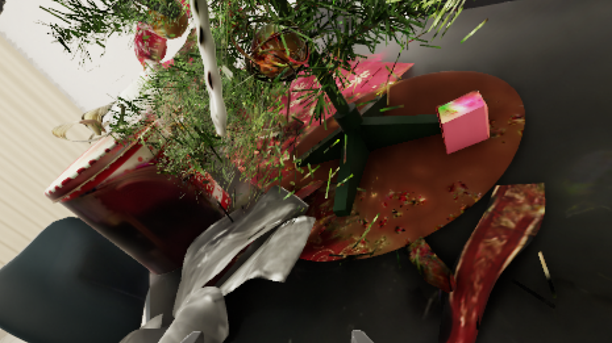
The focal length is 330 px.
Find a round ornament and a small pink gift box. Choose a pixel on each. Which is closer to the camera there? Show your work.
Round ornament: pixel (274, 61), depth: about 17.0 cm
Small pink gift box: pixel (467, 128), depth: about 27.9 cm
Depths: 17.0 < 27.9
Closer: round ornament
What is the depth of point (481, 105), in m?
0.266
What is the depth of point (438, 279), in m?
0.203
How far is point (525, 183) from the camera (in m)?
0.239
